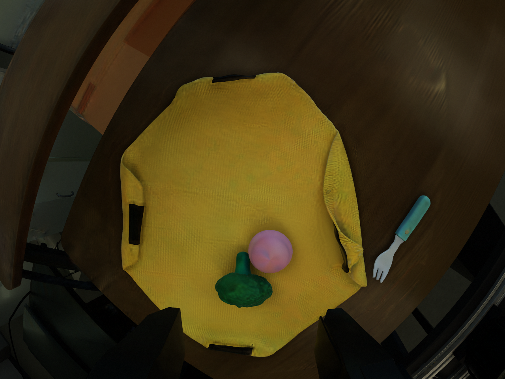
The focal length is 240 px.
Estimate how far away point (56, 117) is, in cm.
13.6
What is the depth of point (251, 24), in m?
0.228
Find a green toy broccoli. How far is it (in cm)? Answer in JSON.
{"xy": [231, 289], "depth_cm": 20.6}
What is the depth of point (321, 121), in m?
0.227
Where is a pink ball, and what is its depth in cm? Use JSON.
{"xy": [261, 252], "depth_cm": 21.0}
